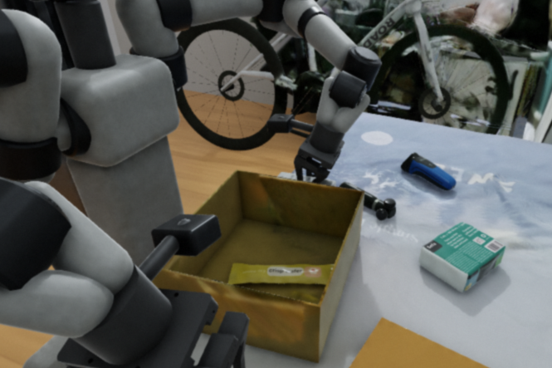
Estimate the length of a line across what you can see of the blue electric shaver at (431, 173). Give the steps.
Actual span: about 13.5 cm
Opposite edges: (406, 159), (453, 187)
Span in the image = sqrt((453 - 406)^2 + (187 - 159)^2) = 55 px
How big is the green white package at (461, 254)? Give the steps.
Actual span: about 10.8 cm
Opposite edges: (435, 237), (488, 272)
Span in the image = sqrt((488 - 435)^2 + (272 - 237)^2) = 64 px
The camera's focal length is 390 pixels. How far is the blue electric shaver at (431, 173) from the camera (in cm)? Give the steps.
Distance = focal length * actual span / span in the image = 390 * 13.5 / 55 = 95.7 cm
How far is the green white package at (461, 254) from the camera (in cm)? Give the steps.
Distance = focal length * actual span / span in the image = 390 * 10.8 / 64 = 65.8 cm
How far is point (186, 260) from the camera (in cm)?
62.1
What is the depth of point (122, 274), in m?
0.249
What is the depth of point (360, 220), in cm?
71.1
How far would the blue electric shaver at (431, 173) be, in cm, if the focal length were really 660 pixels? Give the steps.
Distance = focal length * actual span / span in the image = 660 * 13.5 / 55 = 162.0 cm
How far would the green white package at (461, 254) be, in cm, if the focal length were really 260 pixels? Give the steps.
Distance = focal length * actual span / span in the image = 260 * 10.8 / 64 = 43.9 cm
